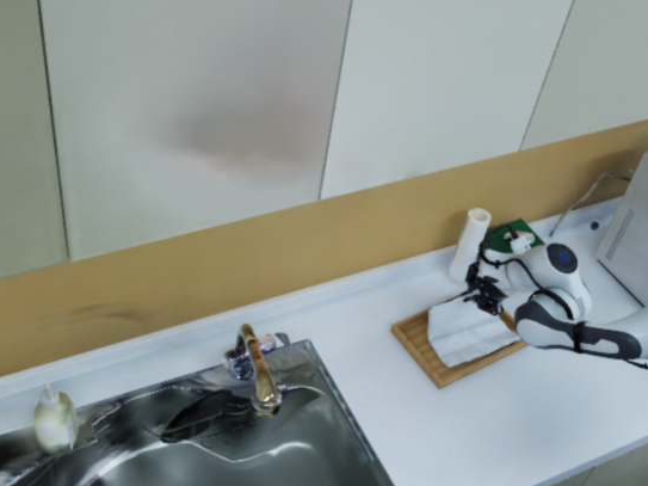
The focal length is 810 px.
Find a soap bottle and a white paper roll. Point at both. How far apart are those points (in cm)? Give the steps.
Soap bottle: pixel (49, 434), depth ~ 163.5 cm
White paper roll: pixel (477, 232), depth ~ 201.3 cm
Gap across the image ~ 104.0 cm
Depth gap = 201.3 - 163.5 = 37.8 cm
Distance = sqrt(gap across the image**2 + depth gap**2) = sqrt(104.0**2 + 37.8**2) = 110.7 cm
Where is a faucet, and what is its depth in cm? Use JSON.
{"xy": [235, 365], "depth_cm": 181.7}
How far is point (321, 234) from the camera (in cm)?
190.0
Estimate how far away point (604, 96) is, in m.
1.469
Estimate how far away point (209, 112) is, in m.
1.108
